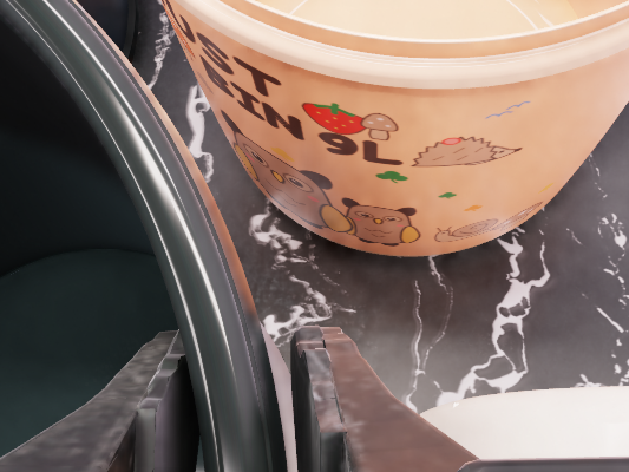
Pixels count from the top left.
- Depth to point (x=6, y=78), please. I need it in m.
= 0.207
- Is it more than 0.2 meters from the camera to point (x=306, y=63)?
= Yes.
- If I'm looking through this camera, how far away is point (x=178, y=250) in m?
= 0.118
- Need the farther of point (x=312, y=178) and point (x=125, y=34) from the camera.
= point (x=125, y=34)
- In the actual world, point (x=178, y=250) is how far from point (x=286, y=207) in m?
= 0.333
